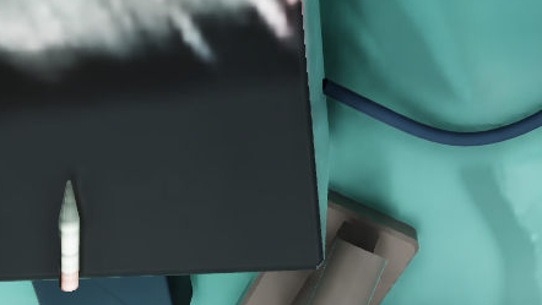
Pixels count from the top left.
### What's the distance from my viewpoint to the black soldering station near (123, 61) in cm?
About 22.3 centimeters

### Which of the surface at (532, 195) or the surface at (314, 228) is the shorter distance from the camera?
The surface at (314, 228)

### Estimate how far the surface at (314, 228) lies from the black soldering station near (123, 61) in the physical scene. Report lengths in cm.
About 7.9 centimeters

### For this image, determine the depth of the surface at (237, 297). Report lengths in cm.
About 38.4 centimeters

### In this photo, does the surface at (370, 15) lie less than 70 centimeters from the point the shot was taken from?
Yes

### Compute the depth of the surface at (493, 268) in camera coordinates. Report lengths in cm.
About 36.2 centimeters

